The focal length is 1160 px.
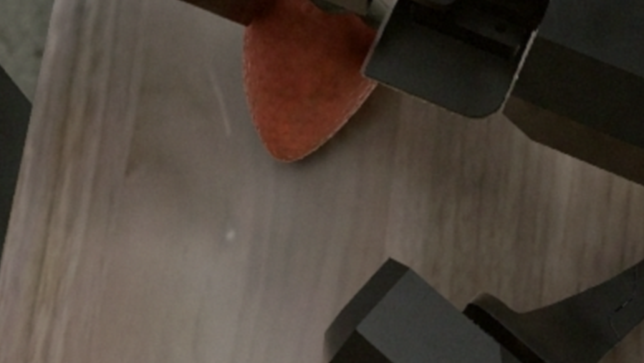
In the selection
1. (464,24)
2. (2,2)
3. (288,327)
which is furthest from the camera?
(2,2)

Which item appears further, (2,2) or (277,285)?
(2,2)

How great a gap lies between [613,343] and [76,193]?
160 mm

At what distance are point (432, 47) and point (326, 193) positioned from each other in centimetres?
10.1

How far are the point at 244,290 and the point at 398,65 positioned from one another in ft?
0.361

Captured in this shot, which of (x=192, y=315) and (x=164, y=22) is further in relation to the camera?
(x=164, y=22)

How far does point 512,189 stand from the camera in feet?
1.096

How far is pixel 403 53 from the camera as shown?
24.2cm

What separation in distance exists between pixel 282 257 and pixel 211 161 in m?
0.036

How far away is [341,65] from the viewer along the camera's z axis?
1.013 ft

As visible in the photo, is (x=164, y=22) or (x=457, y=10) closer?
(x=457, y=10)

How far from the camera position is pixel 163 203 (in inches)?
13.24

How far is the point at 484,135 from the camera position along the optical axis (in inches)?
13.34

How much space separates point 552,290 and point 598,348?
0.211 ft

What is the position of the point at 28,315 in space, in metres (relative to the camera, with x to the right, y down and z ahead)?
(-0.083, 0.038, 0.328)

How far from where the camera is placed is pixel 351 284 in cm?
32.8

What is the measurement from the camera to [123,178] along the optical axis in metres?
0.339

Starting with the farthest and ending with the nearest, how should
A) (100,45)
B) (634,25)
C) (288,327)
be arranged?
(100,45) → (288,327) → (634,25)

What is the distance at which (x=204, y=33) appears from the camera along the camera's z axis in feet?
1.150

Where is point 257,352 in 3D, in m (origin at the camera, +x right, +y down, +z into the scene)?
(-0.018, 0.048, 0.323)

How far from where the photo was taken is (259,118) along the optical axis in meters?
0.323

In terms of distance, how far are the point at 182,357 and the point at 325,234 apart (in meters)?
0.053

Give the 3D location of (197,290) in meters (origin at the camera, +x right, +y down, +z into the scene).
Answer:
(-0.035, 0.031, 0.329)
